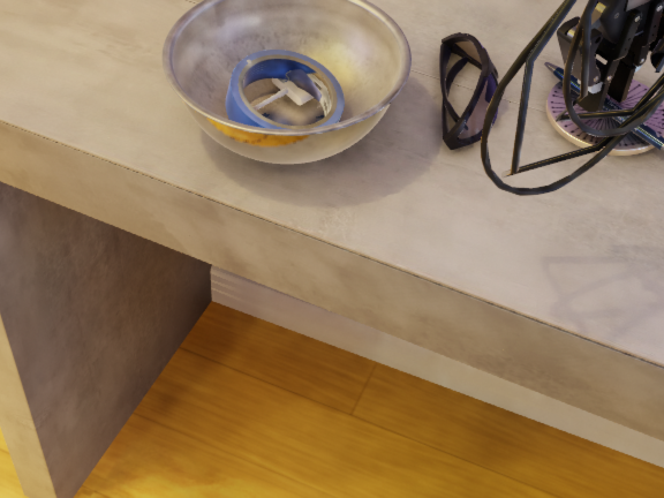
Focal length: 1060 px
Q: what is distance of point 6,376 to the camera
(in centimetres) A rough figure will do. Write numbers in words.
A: One hundred twenty-four centimetres.
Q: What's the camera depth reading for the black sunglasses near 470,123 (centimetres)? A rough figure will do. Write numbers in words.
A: Eighty-eight centimetres.
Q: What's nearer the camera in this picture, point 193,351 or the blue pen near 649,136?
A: The blue pen near 649,136.
